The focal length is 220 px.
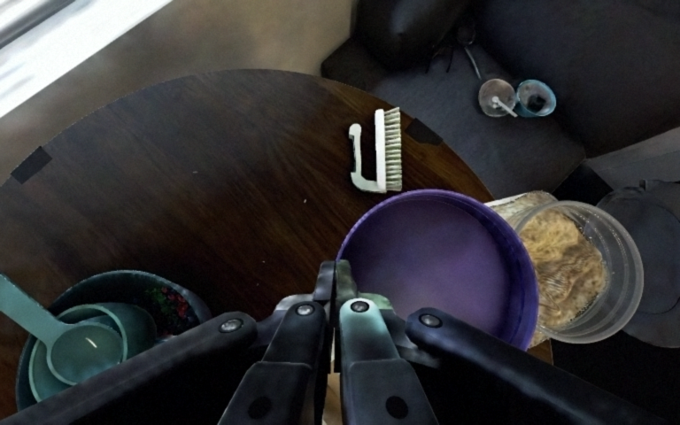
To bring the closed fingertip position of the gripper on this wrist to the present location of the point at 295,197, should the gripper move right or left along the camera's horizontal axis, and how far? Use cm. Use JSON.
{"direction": "left", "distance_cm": 5.7}

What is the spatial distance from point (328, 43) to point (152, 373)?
1290 millimetres

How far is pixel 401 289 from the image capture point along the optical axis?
0.115 metres

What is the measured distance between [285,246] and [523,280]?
239mm

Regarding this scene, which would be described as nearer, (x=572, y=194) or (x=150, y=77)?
(x=150, y=77)

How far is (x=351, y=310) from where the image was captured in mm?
63

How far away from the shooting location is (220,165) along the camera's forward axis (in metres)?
0.299

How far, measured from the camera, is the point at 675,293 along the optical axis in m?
0.933

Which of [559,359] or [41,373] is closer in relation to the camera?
[41,373]

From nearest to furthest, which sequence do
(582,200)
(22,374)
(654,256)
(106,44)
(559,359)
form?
(22,374), (106,44), (654,256), (559,359), (582,200)

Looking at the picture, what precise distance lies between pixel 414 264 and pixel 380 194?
188 millimetres

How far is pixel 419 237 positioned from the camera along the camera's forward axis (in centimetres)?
11.8

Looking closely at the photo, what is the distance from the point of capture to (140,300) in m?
0.264

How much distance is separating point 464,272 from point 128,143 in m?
0.414

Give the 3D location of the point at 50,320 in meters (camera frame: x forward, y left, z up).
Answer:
(0.206, 0.267, -0.100)

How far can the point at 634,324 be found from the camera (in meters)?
0.913

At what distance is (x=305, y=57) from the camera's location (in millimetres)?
1004

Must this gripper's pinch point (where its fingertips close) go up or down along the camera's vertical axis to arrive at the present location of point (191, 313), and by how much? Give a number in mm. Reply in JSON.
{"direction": "down", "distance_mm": 88}

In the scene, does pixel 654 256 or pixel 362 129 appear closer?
pixel 362 129

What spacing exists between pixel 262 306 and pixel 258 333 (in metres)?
0.242

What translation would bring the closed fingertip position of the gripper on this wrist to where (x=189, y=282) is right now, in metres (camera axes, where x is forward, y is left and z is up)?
(0.169, 0.186, -0.053)

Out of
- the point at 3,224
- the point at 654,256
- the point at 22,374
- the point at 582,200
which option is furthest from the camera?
the point at 582,200

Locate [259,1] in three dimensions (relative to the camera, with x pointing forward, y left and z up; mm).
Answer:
(686, 246, 649)

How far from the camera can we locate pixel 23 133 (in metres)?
0.542

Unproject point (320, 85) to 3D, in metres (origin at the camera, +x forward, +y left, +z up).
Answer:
(0.316, 0.028, 0.180)

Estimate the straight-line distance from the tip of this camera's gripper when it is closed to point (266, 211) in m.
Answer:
0.208

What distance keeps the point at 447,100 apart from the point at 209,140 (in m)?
1.038
